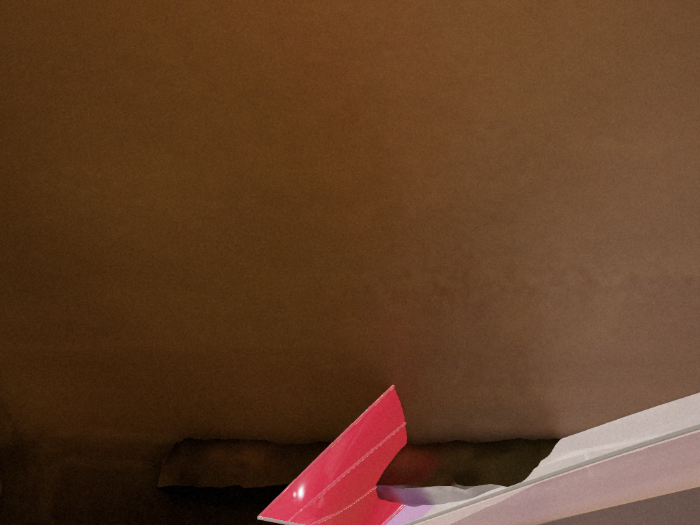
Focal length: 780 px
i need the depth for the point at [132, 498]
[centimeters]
23.3
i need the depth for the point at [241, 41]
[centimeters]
11.4
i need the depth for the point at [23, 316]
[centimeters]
21.1
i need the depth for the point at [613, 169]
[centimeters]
12.6
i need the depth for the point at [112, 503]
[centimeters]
23.6
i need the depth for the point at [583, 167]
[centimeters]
12.6
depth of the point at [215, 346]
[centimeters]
19.8
